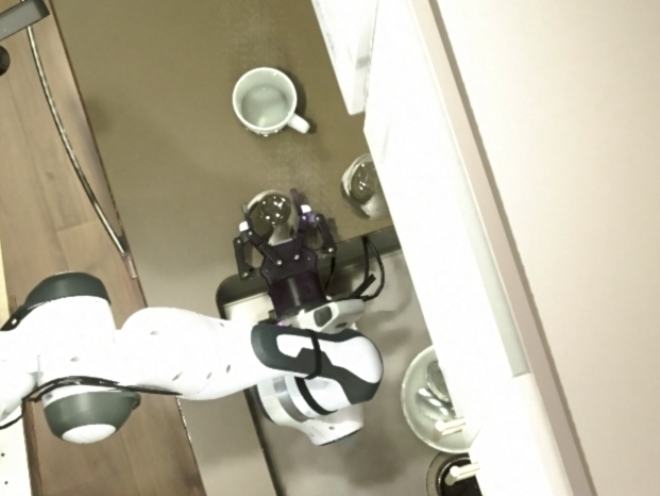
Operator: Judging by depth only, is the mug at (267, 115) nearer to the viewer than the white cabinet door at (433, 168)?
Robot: no
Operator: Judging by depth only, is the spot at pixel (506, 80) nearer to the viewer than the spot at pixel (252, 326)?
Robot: yes
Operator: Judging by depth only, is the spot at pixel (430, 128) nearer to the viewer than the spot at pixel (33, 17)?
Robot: yes
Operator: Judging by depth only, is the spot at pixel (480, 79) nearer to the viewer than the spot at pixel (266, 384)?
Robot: yes
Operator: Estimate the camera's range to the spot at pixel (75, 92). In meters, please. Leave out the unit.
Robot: 5.51
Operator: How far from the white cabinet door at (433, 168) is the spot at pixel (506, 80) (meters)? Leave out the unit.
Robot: 0.19
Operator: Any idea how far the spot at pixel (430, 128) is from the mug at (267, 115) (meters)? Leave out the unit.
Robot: 1.31
